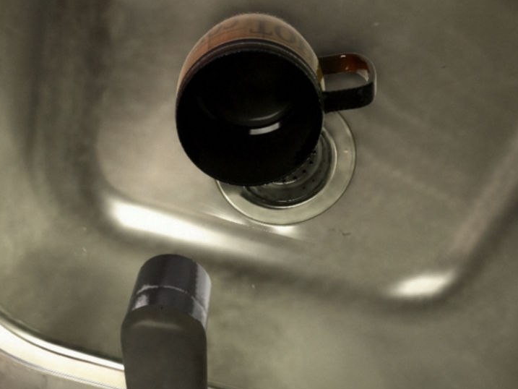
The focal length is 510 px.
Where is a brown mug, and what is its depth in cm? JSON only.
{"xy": [223, 121], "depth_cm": 39.5}
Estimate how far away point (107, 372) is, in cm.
34.6
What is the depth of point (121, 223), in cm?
44.8
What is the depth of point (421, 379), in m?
0.40
